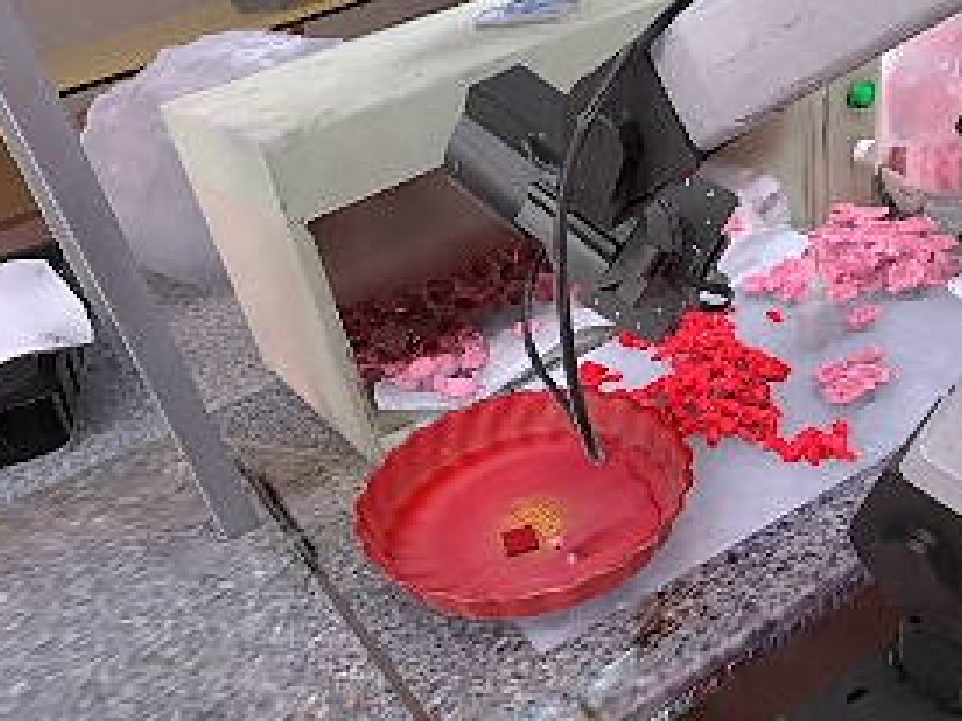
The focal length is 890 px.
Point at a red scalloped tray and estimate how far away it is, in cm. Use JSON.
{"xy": [536, 460], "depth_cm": 74.1}
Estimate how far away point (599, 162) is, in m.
0.398
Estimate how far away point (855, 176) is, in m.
0.994
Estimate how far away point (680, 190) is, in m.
0.540
